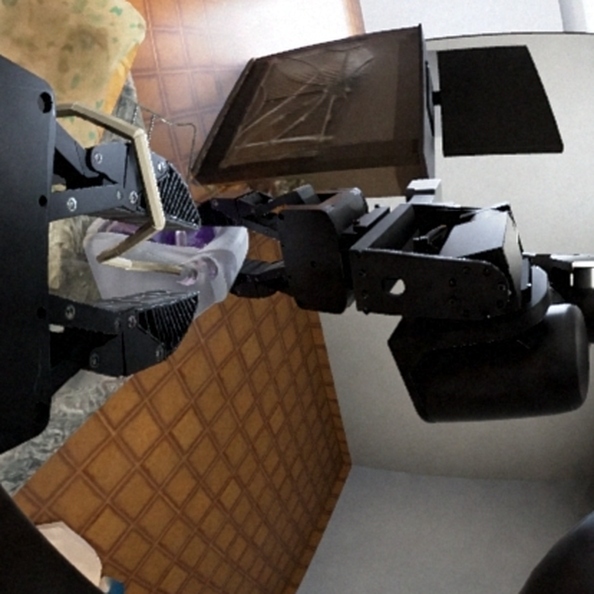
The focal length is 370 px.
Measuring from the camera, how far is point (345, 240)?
23.6 centimetres

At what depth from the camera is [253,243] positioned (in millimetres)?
2018

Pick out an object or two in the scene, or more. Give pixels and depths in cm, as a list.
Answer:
- bent tube (65, 108): 11.4 cm

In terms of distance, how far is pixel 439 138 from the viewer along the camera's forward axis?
169.8cm

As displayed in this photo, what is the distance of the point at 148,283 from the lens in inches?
9.56

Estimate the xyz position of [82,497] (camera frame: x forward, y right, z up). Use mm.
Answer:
(1063, -779, -754)

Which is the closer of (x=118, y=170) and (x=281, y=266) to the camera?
(x=118, y=170)

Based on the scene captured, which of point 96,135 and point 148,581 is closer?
point 96,135

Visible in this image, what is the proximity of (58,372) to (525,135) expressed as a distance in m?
1.44

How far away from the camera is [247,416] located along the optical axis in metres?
2.04

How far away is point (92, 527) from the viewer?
1080mm

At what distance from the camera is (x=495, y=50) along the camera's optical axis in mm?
1261

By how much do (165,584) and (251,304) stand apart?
1602 millimetres

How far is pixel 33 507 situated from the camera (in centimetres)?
87.9

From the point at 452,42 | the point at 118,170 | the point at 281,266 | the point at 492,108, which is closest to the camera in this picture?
the point at 118,170

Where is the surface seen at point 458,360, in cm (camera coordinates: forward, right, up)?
(22.8, 10.6, -4.5)

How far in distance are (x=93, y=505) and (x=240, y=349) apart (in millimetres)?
1104

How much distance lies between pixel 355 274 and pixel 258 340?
6.375 ft
